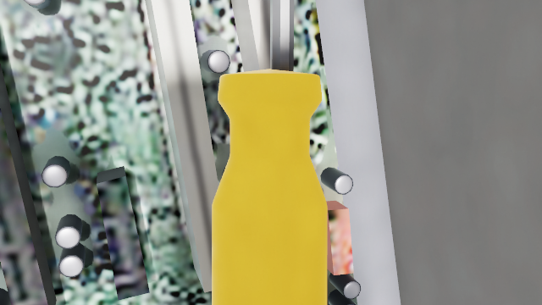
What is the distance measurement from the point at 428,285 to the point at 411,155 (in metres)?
0.038

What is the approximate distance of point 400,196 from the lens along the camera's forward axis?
15.3 centimetres

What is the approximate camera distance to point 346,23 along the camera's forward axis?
0.148 m

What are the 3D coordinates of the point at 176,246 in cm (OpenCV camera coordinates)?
(-2.4, 2.3, 13.3)

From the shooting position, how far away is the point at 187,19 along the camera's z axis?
0.109m

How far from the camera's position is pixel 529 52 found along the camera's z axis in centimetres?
9.7

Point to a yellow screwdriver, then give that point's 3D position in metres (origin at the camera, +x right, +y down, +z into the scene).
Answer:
(269, 205), at (0.000, 0.008, 0.078)

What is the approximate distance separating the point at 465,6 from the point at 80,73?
8.5cm

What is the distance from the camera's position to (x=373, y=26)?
14.6 centimetres

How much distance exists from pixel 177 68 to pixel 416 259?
0.291ft

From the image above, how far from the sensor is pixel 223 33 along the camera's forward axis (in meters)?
0.127

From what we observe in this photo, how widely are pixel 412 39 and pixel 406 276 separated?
7.2 centimetres

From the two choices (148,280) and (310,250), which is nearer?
(310,250)

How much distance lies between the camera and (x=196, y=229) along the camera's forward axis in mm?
118

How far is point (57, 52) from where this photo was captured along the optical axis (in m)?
0.117

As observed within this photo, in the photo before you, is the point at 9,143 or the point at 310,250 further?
the point at 9,143

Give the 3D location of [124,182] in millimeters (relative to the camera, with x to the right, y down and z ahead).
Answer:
(-32, 7, 115)

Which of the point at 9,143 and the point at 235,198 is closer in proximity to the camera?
the point at 235,198
